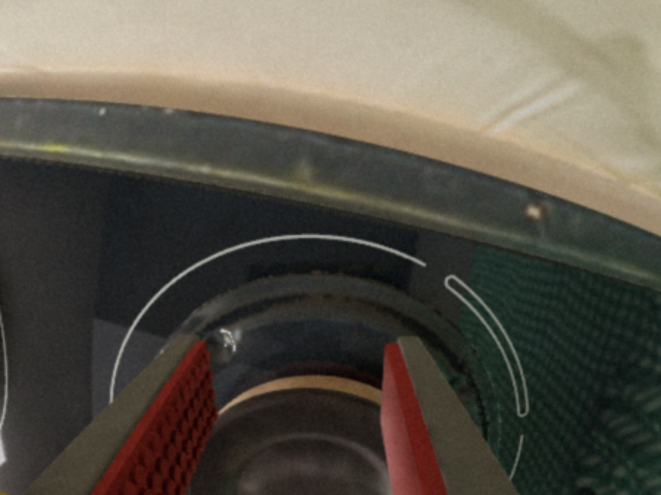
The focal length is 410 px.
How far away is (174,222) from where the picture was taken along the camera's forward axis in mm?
151

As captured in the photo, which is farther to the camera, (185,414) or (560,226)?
(560,226)

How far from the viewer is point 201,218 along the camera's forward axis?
15.0 centimetres

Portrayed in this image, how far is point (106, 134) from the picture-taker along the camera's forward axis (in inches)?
5.98

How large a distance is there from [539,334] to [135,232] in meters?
0.17

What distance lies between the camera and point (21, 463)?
0.16m

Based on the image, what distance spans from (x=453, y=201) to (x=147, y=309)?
0.13 m

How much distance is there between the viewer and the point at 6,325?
15.5 cm

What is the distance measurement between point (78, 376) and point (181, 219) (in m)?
0.09

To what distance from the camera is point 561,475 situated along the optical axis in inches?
6.13

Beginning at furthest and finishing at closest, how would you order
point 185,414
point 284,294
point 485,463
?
1. point 284,294
2. point 185,414
3. point 485,463

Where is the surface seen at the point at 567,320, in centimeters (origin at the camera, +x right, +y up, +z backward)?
(10.1, -3.0, -15.1)

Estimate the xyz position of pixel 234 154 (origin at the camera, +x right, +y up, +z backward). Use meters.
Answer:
(-0.037, 0.036, -0.152)

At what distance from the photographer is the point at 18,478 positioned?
0.530 ft

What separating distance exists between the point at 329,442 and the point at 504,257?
0.312 ft

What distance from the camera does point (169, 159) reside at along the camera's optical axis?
152 millimetres

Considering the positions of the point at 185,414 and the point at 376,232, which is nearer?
the point at 185,414

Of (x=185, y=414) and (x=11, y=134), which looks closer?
(x=185, y=414)

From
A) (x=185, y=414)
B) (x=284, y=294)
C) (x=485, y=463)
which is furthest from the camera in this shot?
(x=284, y=294)

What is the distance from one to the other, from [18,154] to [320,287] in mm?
159

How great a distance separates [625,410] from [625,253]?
0.259ft

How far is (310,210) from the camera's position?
15.0cm

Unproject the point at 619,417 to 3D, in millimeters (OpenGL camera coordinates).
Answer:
(143, -82, -153)
